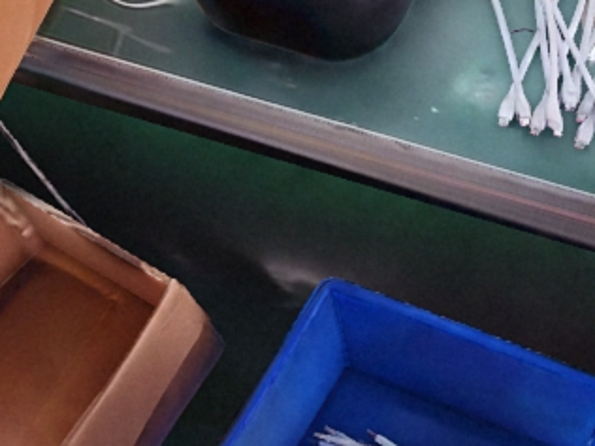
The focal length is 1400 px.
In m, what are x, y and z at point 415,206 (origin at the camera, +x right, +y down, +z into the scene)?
(0.174, -0.025, 2.070)

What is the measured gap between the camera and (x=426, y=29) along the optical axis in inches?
49.36

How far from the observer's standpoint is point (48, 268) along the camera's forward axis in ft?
4.302

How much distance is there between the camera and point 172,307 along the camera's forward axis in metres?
1.214

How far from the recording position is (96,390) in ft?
4.167

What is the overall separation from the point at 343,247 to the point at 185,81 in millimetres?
824

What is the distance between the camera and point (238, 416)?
3.937 feet

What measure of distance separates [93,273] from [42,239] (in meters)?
0.057

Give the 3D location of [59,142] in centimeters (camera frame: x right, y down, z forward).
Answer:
(-37.2, -12.7, 223.0)

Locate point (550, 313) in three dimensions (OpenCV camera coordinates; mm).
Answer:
(353, 126, 1930)

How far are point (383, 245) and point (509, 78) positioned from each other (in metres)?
0.844

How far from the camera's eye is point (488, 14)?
49.45 inches

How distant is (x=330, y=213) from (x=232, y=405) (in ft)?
1.124

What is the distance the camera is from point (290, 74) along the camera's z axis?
48.83 inches

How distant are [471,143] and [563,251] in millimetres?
860

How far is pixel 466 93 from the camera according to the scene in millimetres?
1203

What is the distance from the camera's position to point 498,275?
1.978 metres

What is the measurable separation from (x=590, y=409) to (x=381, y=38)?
1.220ft
